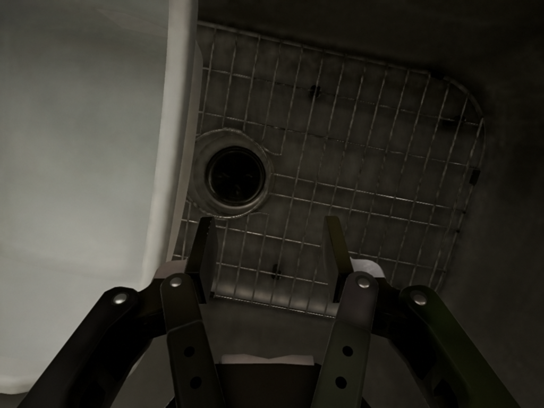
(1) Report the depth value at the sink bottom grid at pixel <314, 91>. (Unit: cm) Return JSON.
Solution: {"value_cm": 38.3}
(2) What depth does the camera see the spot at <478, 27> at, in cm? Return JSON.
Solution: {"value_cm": 28.1}
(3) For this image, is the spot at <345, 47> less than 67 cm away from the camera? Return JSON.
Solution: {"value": true}
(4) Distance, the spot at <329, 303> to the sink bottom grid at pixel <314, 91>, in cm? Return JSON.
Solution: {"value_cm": 30.7}
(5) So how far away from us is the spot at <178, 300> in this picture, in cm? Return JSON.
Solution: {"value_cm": 10.7}
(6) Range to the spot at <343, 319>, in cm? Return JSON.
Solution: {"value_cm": 10.0}
